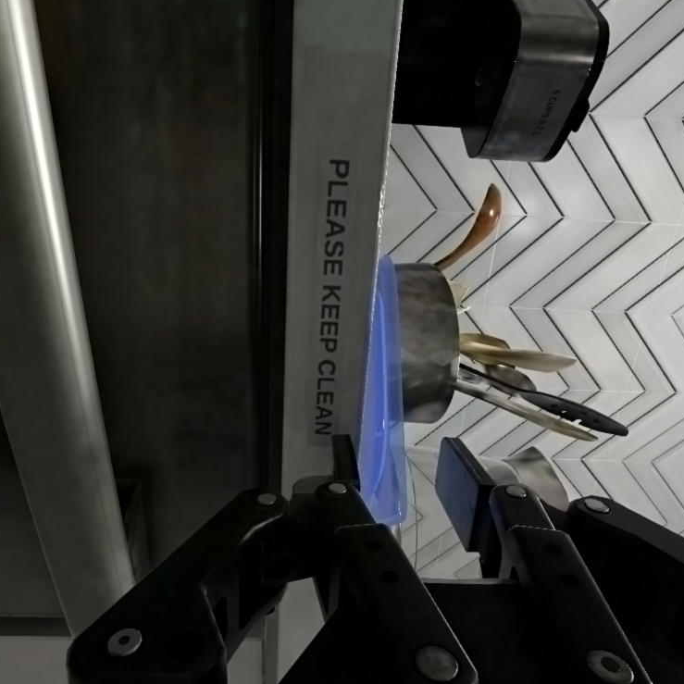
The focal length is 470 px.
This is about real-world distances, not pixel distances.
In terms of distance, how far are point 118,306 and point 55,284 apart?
50 millimetres

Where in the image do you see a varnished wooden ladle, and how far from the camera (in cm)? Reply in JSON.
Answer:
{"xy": [491, 217], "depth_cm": 61.5}

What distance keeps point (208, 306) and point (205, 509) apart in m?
0.094

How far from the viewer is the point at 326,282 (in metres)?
0.161

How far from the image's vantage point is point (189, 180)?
0.168 meters

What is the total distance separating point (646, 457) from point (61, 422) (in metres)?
1.090

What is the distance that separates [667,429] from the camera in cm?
93.7

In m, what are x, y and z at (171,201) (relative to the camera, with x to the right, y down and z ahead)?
(-0.061, -0.049, 0.169)

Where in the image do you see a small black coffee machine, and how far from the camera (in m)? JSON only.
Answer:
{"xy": [502, 42], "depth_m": 0.509}

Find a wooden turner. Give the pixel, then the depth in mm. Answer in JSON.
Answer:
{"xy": [554, 365], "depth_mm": 635}

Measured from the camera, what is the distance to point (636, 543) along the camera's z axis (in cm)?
10.4

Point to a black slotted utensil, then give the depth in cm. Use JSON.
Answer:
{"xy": [595, 422], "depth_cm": 56.5}

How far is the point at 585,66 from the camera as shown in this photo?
486mm

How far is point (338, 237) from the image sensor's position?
15.8 centimetres

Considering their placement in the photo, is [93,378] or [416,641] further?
[93,378]

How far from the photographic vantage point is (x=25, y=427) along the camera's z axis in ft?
0.462

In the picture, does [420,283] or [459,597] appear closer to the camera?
[459,597]

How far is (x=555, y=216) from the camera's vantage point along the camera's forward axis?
806mm

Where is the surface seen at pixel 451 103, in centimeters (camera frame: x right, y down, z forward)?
(13.2, -29.1, 61.9)

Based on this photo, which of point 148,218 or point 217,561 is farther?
point 148,218

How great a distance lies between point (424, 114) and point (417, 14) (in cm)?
10.0
